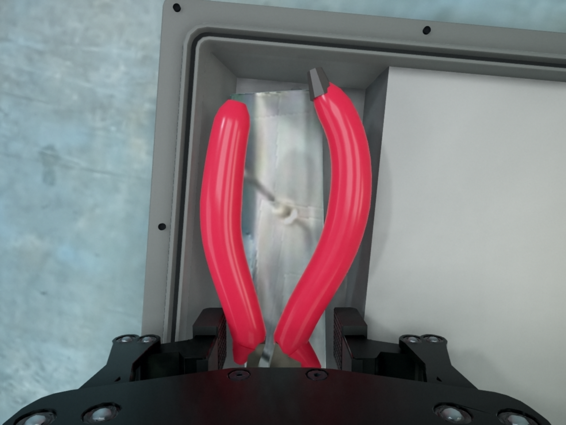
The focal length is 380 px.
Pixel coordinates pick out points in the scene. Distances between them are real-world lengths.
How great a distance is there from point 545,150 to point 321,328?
0.102 meters

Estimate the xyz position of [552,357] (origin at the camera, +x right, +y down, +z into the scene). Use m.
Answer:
(0.095, 0.051, 0.133)

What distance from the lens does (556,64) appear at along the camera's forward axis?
0.402ft

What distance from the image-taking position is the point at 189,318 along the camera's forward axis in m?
0.133

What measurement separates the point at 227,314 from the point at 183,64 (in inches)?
3.18

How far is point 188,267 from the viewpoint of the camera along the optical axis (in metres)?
0.127

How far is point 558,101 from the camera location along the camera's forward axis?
128mm

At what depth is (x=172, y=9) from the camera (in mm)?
122

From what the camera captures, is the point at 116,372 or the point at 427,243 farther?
the point at 427,243

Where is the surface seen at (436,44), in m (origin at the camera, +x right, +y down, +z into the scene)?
(0.049, -0.053, 0.119)

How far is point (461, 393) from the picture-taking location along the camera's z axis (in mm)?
71

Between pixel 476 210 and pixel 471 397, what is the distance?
7.7 centimetres

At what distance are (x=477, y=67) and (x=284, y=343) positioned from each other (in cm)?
10.9

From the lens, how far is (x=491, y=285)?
0.131 meters

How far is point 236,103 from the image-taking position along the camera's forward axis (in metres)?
0.116

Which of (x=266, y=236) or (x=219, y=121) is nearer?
(x=219, y=121)

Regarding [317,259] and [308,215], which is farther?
[308,215]
